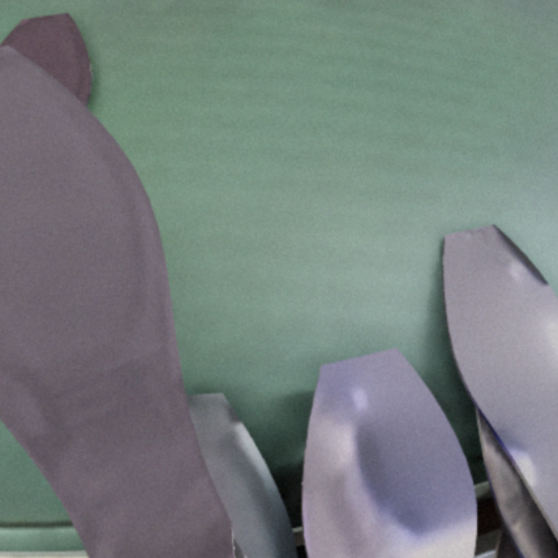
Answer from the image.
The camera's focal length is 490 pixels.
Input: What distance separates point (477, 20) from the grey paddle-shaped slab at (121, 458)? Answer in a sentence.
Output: I'd say 15.2 in.
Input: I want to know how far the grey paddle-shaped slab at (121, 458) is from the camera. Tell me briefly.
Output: About 5.1 in from the camera.
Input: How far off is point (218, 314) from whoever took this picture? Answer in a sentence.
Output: The depth is 9.1 in.
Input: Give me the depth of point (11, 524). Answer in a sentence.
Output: The camera is 7.2 in from point (11, 524).
